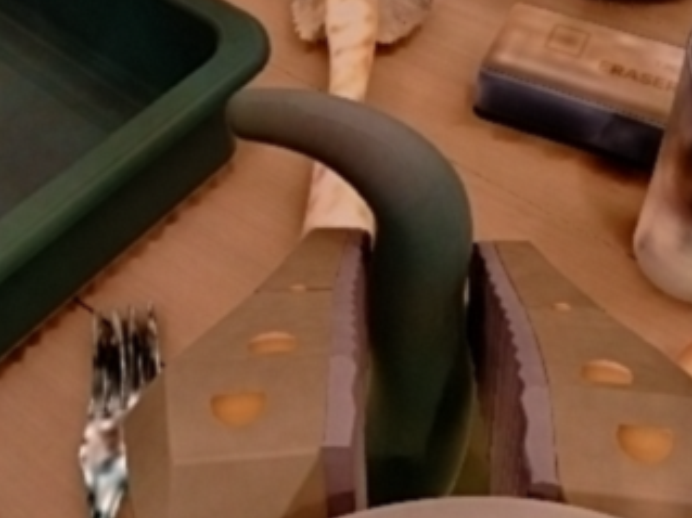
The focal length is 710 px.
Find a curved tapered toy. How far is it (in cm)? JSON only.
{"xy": [402, 425], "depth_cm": 18.1}
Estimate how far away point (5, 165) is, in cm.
32.3
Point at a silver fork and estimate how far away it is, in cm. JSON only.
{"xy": [111, 488], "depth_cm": 23.9}
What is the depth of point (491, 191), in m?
0.322
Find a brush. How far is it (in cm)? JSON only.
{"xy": [350, 9], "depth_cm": 35.2}
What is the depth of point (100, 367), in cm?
26.6
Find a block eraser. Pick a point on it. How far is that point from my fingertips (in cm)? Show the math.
Where the fingertips would meet: at (419, 281), depth ≈ 17.7 cm
Block eraser: at (580, 61), depth ≈ 32.5 cm
Ahead = object depth - fingertip depth = 32.5 - 17.7 = 14.8 cm
Right of the fingertips ≈ 7.8 cm
Down from the fingertips ≈ -8.7 cm
Distance = √(ahead² + right² + down²) = √(14.8² + 7.8² + (-8.7)²) = 18.9 cm
